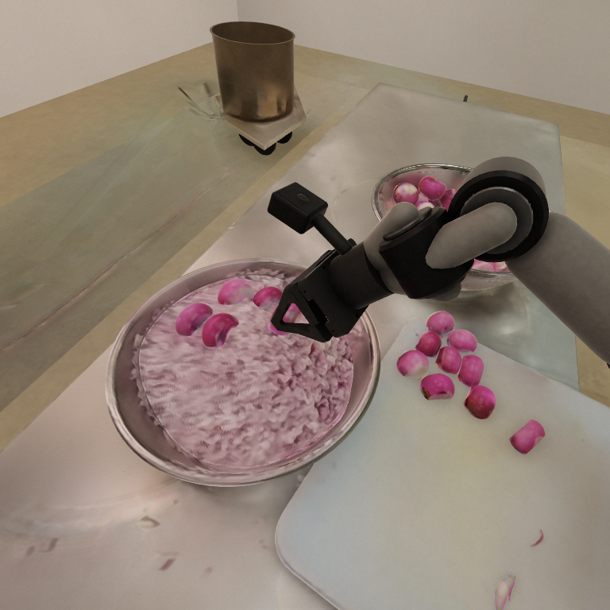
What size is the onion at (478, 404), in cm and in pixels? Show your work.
Actual size ≈ 4.6 cm
Edge pixels: (473, 416), (487, 387)
Size in the image = √((487 - 473)² + (416 - 387)²) = 32 px
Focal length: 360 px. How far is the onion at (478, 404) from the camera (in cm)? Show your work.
Distance = focal length × actual size / size in the image = 360 × 4.6 / 32 = 51.7 cm
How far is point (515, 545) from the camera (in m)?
0.402
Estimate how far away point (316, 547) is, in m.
0.383
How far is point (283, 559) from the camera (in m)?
0.374
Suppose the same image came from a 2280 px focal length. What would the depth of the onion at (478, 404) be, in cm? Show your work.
Distance = focal length × actual size / size in the image = 2280 × 4.6 / 32 = 327.8 cm
